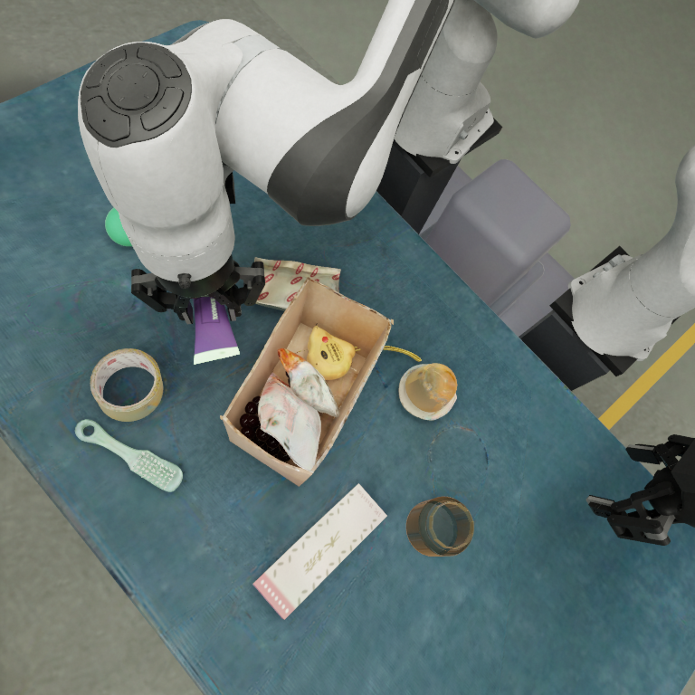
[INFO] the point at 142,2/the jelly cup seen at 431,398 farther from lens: the point at 142,2
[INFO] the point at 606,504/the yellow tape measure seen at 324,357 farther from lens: the yellow tape measure seen at 324,357
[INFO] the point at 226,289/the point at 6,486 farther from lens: the point at 6,486
